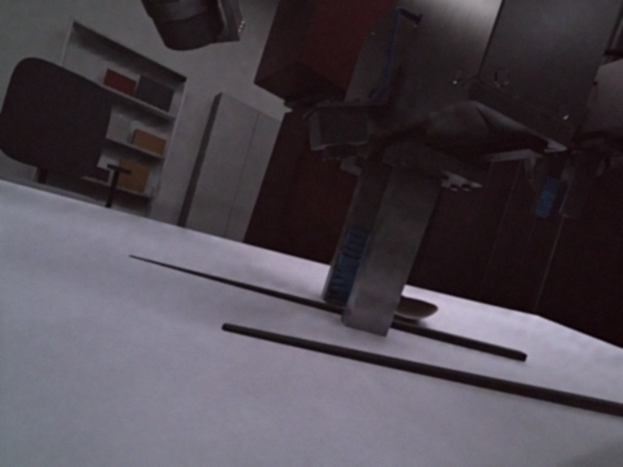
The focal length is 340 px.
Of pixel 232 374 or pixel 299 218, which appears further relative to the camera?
pixel 299 218

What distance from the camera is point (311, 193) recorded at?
1.725 feet

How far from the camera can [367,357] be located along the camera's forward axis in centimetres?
12.0

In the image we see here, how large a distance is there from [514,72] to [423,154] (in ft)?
0.128

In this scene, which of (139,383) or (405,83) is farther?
(405,83)

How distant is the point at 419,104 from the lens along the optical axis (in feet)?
0.426

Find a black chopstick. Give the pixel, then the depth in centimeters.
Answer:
[425, 333], 19.0 centimeters

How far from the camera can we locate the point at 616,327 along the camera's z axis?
1256 mm

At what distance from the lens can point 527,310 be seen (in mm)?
1646

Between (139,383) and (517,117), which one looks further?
(517,117)

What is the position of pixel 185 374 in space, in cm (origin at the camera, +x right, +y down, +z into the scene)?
(-2.8, 3.1, 7.4)

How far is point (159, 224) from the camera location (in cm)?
24.1

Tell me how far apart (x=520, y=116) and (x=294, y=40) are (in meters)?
0.458

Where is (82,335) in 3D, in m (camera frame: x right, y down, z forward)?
(-0.051, 0.023, 0.075)

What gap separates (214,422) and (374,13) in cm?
57.9

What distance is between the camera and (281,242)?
1.701 feet

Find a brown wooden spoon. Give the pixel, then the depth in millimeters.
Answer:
(416, 311), 207 millimeters

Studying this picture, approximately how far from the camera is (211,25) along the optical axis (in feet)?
0.995

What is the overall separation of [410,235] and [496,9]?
0.293 feet
